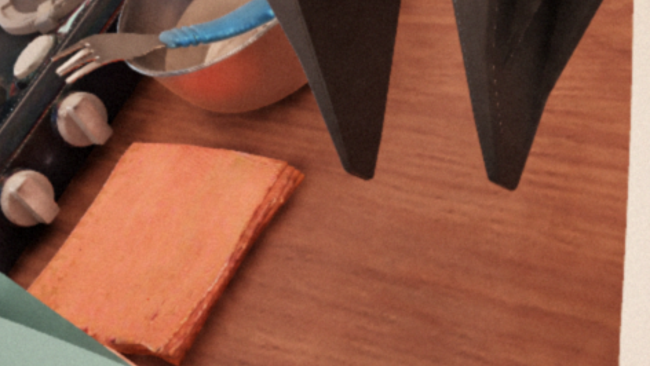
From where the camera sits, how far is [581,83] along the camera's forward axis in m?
0.398

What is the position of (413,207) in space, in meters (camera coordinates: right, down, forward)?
(0.034, 0.009, 0.405)

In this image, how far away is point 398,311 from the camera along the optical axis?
0.380 m

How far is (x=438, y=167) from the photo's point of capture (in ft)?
1.348

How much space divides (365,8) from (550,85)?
0.209 feet

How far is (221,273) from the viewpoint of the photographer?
42.6 cm

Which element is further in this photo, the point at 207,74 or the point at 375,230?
the point at 207,74

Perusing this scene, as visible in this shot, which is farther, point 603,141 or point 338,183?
point 338,183

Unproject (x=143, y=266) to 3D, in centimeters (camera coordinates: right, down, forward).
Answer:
(-7.7, 3.6, 45.1)

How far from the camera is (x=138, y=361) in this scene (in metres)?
0.434

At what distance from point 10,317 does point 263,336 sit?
0.530 ft

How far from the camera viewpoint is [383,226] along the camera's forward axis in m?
0.408

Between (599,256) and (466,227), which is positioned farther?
(466,227)

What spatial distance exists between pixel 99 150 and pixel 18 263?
0.228 ft

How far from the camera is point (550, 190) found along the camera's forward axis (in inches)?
14.81

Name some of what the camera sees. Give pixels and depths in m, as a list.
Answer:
- orange cloth (112,262): 0.464 m
- blue handled utensil (138,46): 0.485 m

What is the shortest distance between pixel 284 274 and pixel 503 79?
16.7 centimetres

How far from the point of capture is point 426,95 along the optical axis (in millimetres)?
438
